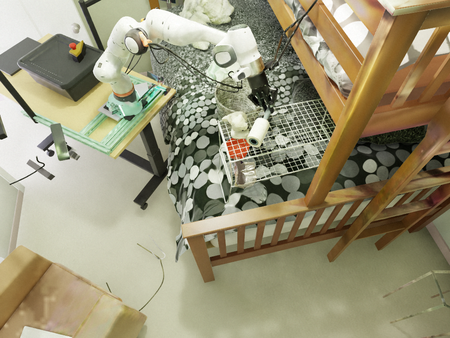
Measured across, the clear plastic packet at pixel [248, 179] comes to 0.10 m.
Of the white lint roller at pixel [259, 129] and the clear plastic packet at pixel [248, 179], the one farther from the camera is the clear plastic packet.
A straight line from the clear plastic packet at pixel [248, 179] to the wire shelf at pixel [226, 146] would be 0.21 m long.
